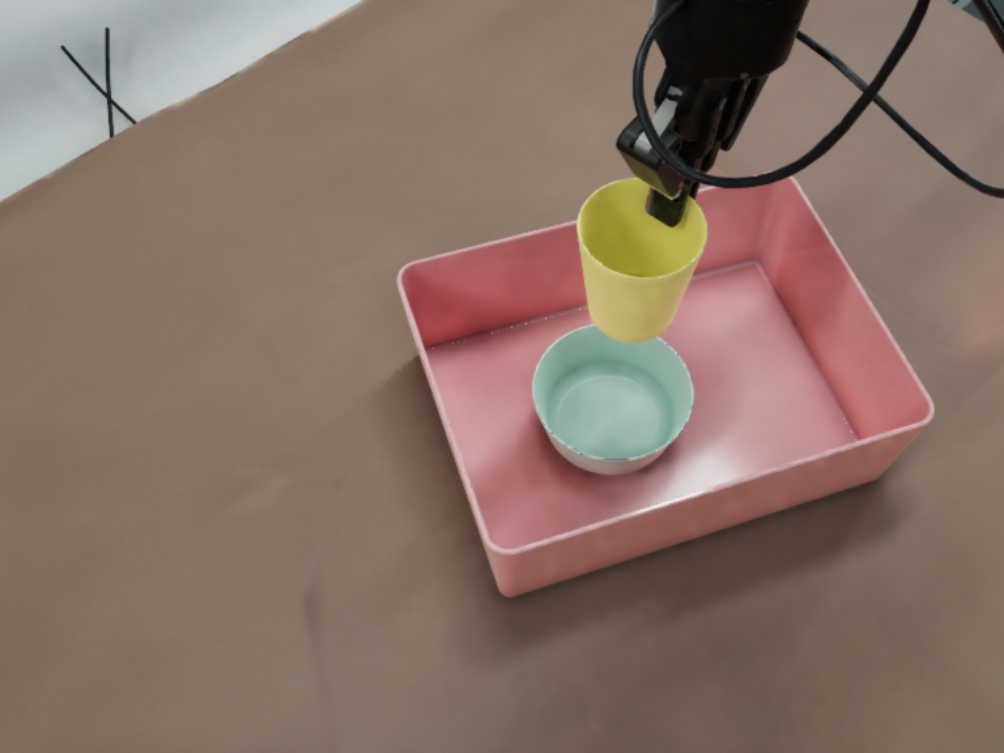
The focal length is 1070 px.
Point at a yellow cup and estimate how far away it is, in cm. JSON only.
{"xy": [620, 300], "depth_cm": 63.2}
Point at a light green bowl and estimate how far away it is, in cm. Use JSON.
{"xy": [639, 415], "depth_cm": 83.1}
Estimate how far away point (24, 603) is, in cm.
74.4
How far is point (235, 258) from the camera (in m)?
0.908
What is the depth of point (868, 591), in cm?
76.7
